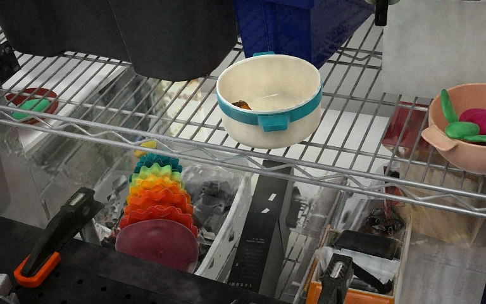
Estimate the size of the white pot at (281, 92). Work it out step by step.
Actual span ≈ 11.9 cm
Edge pixels: (217, 100), (320, 100)
Apparent span = 320 − 217 = 103 px
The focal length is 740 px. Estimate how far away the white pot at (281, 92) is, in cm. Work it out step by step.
Depth = focal length × actual span / apparent span = 740 × 11.9 / 103 = 85.5 cm
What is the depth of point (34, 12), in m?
1.019
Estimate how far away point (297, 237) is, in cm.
157.3
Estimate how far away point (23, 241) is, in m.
0.727
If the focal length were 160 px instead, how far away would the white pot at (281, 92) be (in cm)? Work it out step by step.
Depth = focal length × actual span / apparent span = 160 × 11.9 / 103 = 18.5 cm
